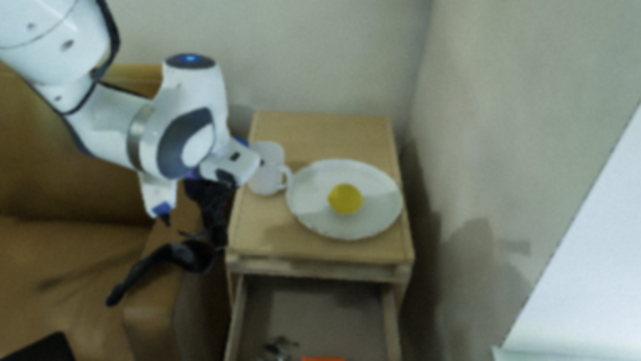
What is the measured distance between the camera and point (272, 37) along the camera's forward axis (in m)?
1.46

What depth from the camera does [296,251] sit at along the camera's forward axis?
99.3 cm

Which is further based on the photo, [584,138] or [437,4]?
[437,4]

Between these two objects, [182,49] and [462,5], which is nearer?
[462,5]

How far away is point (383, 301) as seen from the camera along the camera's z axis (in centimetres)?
110.4

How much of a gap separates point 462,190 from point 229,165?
1.800 feet

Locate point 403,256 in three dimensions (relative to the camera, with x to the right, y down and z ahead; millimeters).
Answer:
(169, 156, 1002)

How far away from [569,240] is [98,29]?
598 mm

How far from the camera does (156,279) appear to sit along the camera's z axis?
950 mm

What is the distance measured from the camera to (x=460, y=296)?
100.2 cm

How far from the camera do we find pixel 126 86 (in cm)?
125.9

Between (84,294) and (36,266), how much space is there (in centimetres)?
18.7

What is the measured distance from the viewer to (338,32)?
1455 mm

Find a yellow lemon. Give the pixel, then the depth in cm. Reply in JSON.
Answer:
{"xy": [349, 198], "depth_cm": 103.4}

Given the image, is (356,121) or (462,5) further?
(356,121)

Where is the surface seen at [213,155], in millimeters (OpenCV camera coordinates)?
(-157, -37, 697)

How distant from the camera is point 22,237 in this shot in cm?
131.9

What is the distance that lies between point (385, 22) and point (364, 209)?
633mm

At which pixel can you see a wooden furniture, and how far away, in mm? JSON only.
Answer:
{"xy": [395, 272], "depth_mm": 1007}

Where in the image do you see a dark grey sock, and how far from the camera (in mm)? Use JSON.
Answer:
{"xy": [200, 257], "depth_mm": 1039}
